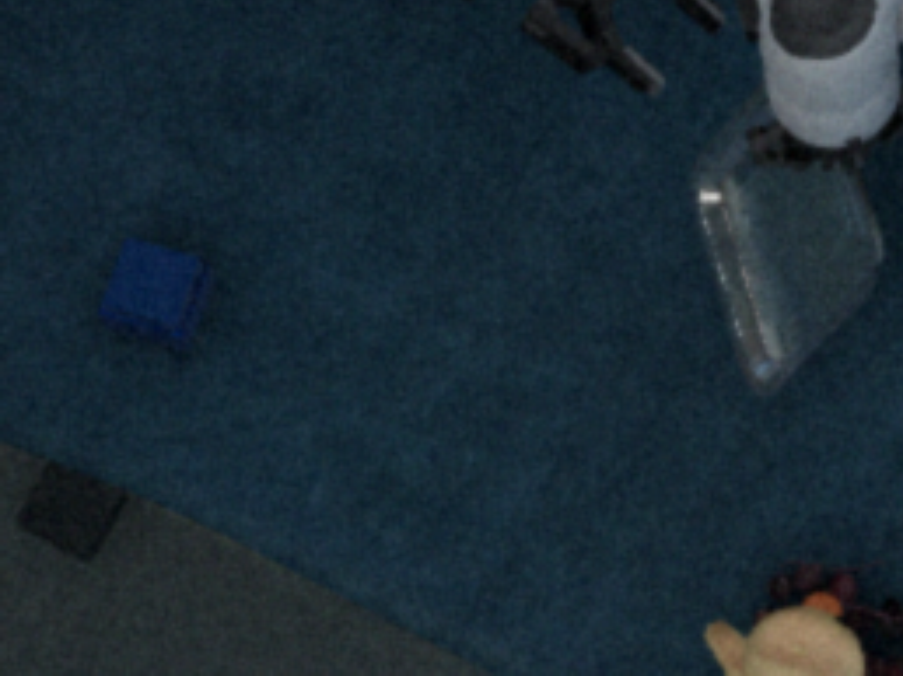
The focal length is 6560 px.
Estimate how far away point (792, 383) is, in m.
4.77
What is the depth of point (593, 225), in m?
4.81
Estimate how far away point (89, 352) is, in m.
4.79
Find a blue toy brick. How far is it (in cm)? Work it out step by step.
Location: (169, 306)
Opposite edges: (112, 279), (202, 309)
Size in pixels = √((202 − 112)² + (309 − 279)²) = 95 px
Physical size ≈ 6.9 cm
Depth = focal length × physical size / size in pixels = 6560 × 6.9 / 95 = 476.5 cm
